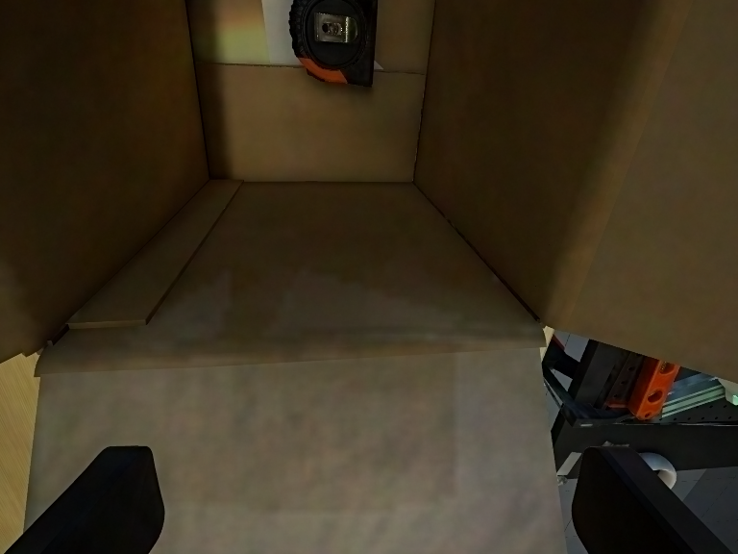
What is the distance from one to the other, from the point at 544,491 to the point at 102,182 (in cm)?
24.2

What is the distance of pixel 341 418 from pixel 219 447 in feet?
0.153

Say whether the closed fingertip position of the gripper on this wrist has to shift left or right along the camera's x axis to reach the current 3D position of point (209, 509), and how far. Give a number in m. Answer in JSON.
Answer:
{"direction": "left", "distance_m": 0.058}

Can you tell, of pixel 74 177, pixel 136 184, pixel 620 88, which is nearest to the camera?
pixel 620 88

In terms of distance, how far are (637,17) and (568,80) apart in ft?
0.108

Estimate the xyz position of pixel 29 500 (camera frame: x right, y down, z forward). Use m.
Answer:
(-0.119, 0.078, 0.132)

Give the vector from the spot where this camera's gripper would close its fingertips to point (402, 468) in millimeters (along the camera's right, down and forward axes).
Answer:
(13, 38, 58)

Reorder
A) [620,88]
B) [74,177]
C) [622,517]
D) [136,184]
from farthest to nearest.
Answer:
[136,184], [74,177], [620,88], [622,517]

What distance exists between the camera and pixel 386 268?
21.2 centimetres

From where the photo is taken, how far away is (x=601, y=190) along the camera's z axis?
0.445 ft

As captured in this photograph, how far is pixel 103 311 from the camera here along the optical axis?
163 mm

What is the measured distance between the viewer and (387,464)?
5.79 inches

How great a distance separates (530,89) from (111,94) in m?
0.208

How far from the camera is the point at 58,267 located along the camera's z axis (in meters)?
0.153

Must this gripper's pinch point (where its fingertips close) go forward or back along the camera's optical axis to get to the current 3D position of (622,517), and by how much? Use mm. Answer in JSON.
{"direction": "back", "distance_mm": 26}

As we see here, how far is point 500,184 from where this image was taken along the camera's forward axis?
206 mm

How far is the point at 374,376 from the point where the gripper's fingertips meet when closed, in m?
0.064

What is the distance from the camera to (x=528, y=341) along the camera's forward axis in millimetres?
161

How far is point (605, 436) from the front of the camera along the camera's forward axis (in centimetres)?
60.4

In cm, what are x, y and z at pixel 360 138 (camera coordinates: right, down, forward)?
(-0.8, -13.3, 36.4)

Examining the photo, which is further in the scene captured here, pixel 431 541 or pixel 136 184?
pixel 136 184

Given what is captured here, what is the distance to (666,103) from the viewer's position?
0.118 meters

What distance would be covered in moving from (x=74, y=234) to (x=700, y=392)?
0.709m

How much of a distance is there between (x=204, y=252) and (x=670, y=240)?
0.737 feet

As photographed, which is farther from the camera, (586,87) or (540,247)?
(540,247)

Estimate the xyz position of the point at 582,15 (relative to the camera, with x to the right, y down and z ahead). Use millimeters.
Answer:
(81, -98, 142)

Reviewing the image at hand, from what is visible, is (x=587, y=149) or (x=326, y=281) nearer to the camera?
(x=587, y=149)
